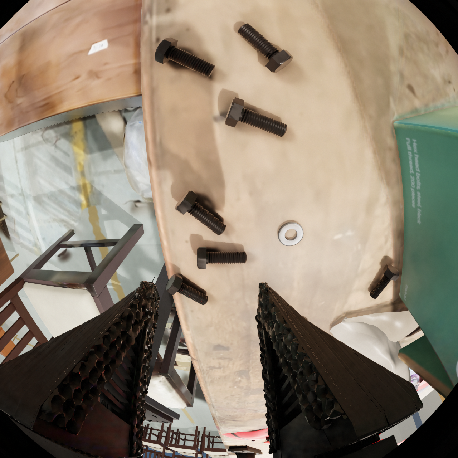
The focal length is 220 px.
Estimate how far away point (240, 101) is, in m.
0.09
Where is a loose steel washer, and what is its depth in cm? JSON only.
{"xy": [287, 242], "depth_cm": 13.6}
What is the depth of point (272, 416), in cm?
6.0
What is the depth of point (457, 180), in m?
0.06
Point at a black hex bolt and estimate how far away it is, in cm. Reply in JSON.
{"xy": [219, 257], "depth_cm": 13.4}
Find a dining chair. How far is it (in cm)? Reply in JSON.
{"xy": [71, 292], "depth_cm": 57.5}
